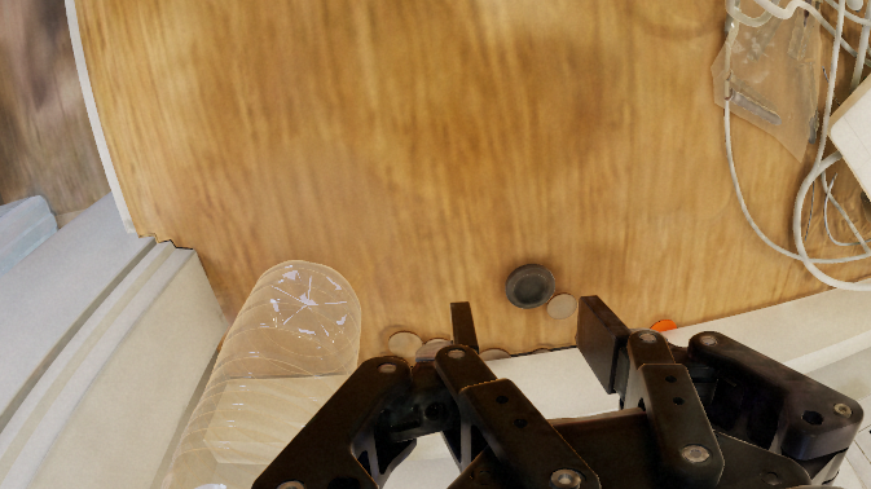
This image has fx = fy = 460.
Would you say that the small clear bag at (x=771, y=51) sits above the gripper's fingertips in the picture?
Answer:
Yes
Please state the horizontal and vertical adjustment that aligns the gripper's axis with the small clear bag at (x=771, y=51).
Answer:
13.7 centimetres right; 12.0 centimetres up
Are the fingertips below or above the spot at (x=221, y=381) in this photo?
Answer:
Above
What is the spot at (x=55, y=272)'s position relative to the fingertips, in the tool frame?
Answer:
25.6 centimetres left; 0.4 centimetres up; 3.8 centimetres forward
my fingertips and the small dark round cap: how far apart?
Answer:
About 7.2 centimetres
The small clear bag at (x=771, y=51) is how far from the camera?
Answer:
About 17.8 centimetres
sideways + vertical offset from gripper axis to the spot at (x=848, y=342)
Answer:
24.2 centimetres right; 5.0 centimetres down
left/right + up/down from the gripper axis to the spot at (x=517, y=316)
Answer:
1.4 centimetres right; 3.4 centimetres down
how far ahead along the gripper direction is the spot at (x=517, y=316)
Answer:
About 7.9 centimetres
